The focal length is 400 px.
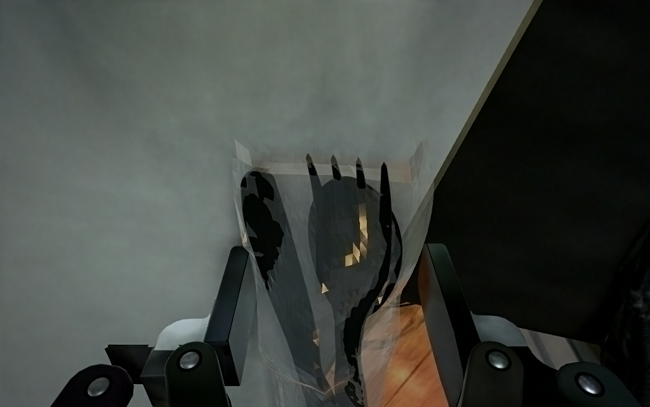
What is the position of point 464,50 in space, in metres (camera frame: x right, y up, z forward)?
(0.033, 0.036, 0.094)

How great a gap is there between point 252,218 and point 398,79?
0.054m

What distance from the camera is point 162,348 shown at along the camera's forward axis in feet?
0.328

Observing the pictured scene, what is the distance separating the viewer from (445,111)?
103 mm

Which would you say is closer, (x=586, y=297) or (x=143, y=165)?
(x=143, y=165)

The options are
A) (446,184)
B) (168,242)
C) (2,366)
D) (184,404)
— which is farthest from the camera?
(446,184)

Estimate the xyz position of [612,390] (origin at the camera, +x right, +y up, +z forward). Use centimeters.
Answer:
(6.2, -4.0, 8.6)

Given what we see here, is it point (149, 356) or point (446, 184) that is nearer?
point (149, 356)

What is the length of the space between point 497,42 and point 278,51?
0.052 metres

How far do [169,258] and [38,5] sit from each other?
0.079 m

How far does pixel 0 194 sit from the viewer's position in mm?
119

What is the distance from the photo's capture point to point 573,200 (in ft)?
1.254

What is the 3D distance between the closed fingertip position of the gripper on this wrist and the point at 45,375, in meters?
0.146

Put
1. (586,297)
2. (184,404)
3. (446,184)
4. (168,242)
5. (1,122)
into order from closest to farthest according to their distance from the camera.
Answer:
(184,404), (1,122), (168,242), (446,184), (586,297)

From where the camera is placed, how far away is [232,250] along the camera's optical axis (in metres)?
0.126

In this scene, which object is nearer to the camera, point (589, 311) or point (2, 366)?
point (2, 366)

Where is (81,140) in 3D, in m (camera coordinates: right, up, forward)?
(-0.066, 0.017, 0.108)

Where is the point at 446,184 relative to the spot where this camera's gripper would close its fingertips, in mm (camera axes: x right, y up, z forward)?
(109, 36, 231)

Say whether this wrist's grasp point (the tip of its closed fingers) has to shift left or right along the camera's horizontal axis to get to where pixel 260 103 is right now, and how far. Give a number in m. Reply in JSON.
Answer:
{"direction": "left", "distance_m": 0.021}

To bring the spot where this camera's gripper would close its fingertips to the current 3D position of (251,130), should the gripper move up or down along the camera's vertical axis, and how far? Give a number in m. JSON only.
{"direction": "up", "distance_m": 0.038}

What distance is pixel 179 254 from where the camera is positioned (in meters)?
0.133

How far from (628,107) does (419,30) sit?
1.079 feet

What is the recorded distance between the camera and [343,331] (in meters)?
0.132

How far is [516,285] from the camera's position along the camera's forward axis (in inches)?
17.82

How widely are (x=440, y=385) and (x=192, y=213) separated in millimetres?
1580

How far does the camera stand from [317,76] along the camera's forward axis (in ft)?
0.321

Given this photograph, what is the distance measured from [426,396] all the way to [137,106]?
167.1 centimetres
